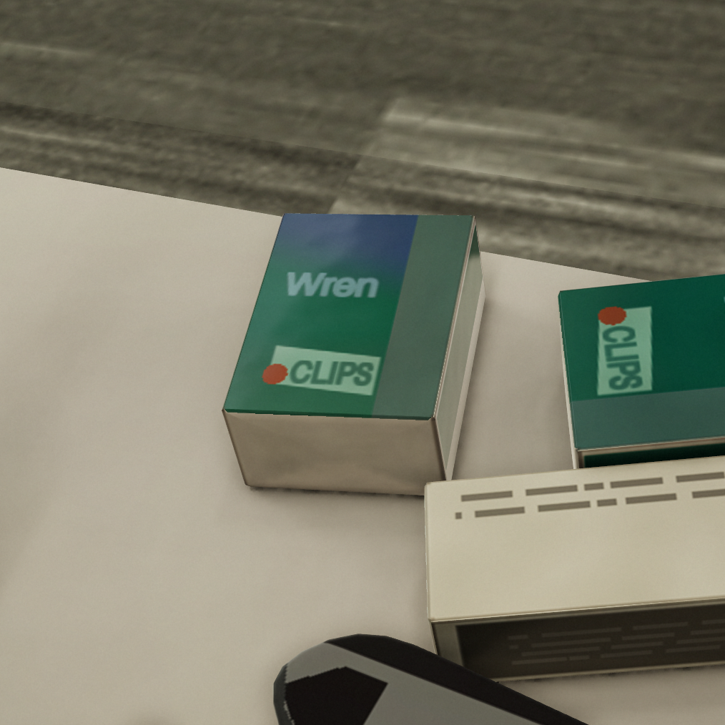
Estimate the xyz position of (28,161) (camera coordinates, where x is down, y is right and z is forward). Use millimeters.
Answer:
(-212, -352, 1763)

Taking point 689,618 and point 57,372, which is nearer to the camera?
point 689,618

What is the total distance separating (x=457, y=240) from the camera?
44.3 cm

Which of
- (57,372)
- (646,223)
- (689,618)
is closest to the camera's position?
(689,618)

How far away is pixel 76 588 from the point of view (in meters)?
0.422

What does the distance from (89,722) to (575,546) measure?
0.399 feet

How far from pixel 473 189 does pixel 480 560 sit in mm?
1270

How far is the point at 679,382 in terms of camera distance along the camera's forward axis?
0.398m

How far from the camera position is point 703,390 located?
1.294ft

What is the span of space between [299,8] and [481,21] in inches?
8.41

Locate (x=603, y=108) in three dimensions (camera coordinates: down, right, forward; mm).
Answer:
(-255, 242, 1678)

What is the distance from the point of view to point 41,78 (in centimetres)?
186.3

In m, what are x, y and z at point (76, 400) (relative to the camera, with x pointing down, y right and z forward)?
(0.011, -0.080, 0.467)

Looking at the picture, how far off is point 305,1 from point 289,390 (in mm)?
1528

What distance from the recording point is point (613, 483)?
0.385 meters

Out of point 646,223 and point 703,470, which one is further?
point 646,223

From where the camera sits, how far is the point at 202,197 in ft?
5.509

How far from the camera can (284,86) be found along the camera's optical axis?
1.784 m

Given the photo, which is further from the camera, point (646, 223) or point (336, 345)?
point (646, 223)

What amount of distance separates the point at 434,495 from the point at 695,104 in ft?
4.396

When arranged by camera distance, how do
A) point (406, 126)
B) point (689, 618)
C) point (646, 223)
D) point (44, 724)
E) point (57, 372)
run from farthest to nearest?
1. point (406, 126)
2. point (646, 223)
3. point (57, 372)
4. point (44, 724)
5. point (689, 618)

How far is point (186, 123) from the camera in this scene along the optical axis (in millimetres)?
1766

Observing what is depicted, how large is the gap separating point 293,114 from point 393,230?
1.320 meters
